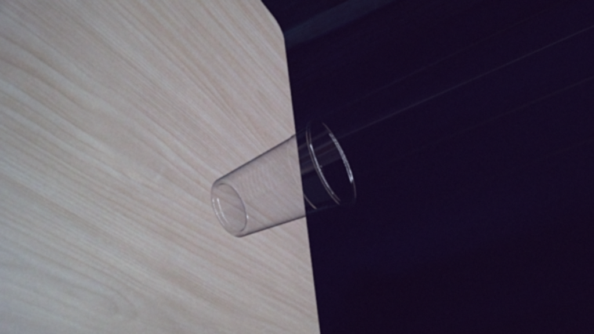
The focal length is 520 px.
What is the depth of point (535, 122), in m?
1.444
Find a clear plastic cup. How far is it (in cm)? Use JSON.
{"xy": [260, 203], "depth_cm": 36.7}
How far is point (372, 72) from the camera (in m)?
1.995
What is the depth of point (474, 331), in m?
1.249
